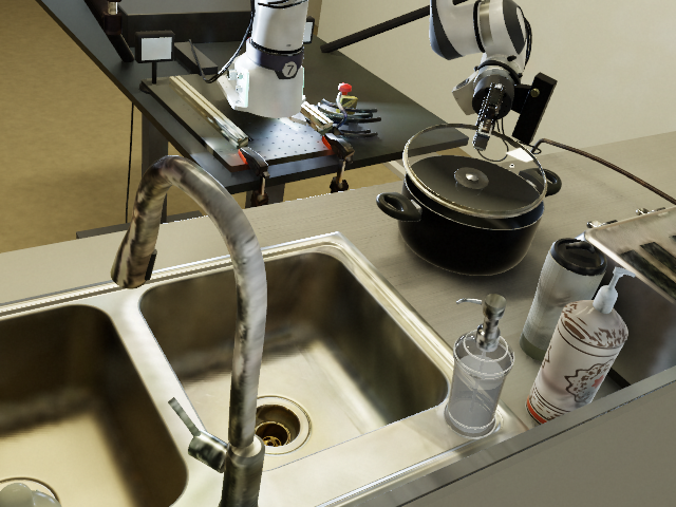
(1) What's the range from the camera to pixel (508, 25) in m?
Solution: 1.42 metres
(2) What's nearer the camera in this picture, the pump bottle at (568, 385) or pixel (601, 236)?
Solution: The pump bottle at (568, 385)
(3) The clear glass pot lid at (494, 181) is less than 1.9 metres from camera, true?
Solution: Yes
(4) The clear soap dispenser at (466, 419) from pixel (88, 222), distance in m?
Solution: 2.19 metres
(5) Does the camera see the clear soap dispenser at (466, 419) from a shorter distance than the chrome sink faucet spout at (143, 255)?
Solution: No
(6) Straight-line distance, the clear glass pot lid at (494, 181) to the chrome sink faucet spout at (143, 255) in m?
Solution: 0.71 metres
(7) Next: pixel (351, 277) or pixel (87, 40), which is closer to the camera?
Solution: Pixel (351, 277)
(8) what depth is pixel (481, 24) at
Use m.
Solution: 1.43 metres
